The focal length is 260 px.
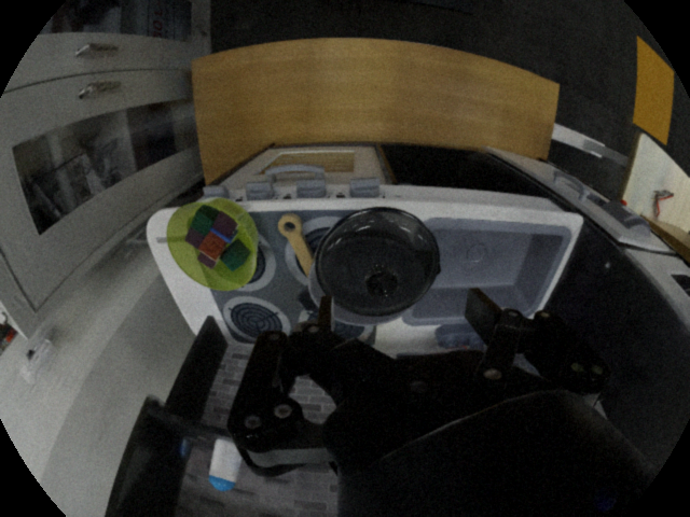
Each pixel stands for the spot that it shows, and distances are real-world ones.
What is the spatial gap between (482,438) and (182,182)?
40.15 inches

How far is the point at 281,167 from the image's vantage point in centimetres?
37.9

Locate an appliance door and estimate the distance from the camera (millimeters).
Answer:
(625, 231), 229 millimeters

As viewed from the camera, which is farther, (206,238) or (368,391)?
(206,238)

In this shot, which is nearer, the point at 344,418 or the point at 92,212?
the point at 344,418

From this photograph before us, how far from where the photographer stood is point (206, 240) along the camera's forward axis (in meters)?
0.269

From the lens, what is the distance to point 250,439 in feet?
0.190

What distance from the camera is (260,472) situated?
63 millimetres

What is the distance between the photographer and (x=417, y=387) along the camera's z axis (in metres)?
0.070

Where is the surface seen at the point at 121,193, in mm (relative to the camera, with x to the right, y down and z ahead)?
(-599, -175, 507)

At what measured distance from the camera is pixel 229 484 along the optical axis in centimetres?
17.9

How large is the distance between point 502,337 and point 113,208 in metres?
0.791

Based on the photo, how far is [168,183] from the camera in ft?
2.341

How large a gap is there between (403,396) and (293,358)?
2.19 inches

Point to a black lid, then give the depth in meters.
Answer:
(372, 245), 0.225 meters

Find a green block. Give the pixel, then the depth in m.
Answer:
(234,256), 0.294 m

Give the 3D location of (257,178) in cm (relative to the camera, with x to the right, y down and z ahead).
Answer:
(-15.4, -14.1, 42.8)

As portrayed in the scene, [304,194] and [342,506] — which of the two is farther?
[304,194]

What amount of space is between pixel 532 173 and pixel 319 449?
0.565 meters

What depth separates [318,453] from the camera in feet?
0.206
